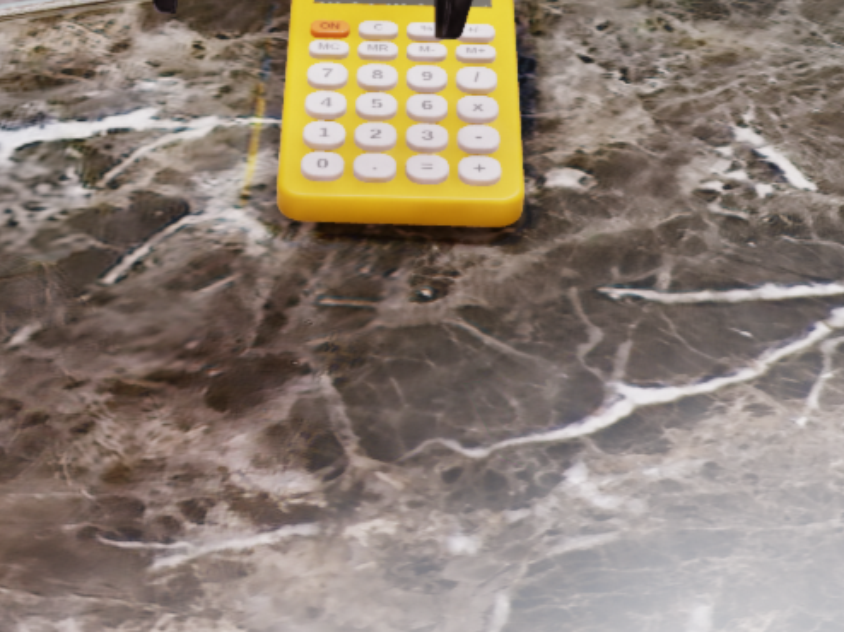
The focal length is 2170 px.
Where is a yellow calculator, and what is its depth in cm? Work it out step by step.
Pixel: (438, 132)
Edge pixels: (285, 84), (517, 91)
Size in the image = √((517 - 285)² + (91 - 84)²) = 232 px
Real size ≈ 7.9 cm
Distance = focal length · real size / size in the image = 2170 · 7.9 / 232 = 73.9 cm
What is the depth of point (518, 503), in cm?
61.0
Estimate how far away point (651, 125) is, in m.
0.745
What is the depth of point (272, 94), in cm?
75.7
